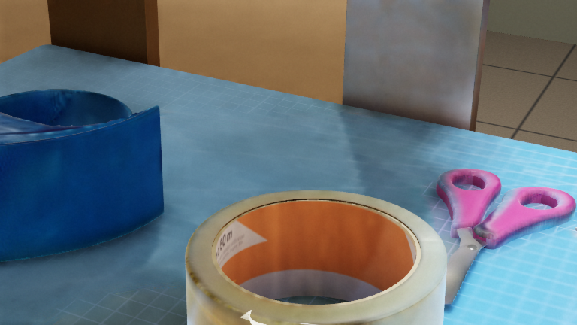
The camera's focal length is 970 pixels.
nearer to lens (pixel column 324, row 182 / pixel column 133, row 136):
pixel column 133, row 136
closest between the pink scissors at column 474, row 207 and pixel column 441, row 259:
pixel column 441, row 259
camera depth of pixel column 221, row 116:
59.4 centimetres
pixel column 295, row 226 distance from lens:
40.7 centimetres
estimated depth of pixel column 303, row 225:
40.7 centimetres
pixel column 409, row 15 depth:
57.7 centimetres
